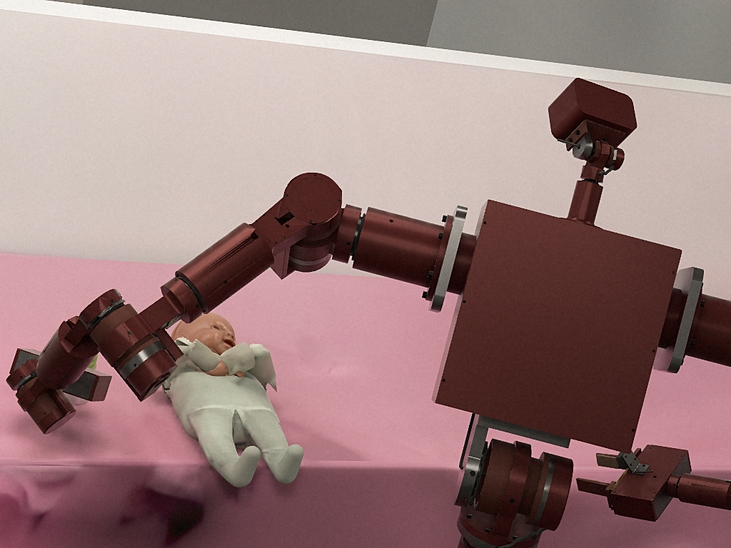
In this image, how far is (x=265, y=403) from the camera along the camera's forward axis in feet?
9.808

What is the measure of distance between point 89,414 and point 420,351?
2.645 feet

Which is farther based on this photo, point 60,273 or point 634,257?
point 60,273

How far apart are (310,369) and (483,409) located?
0.849 metres

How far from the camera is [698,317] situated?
2.541 m

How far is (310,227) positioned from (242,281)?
129mm

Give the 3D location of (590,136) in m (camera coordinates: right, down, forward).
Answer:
(0.332, -0.203, 2.613)

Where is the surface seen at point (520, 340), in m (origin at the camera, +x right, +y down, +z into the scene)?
(0.219, 0.094, 2.504)

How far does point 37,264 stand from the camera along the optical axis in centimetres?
345.7

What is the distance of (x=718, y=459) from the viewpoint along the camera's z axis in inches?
132.56

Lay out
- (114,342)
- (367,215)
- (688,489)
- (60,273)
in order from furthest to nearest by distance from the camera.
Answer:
(60,273) → (688,489) → (367,215) → (114,342)

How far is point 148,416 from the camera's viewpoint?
2.981 meters

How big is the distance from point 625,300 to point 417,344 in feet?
3.512

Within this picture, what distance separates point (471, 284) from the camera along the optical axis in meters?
2.507

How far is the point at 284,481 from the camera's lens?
9.404 feet

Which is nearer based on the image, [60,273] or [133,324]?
[133,324]

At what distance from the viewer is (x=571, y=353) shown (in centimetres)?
250.3
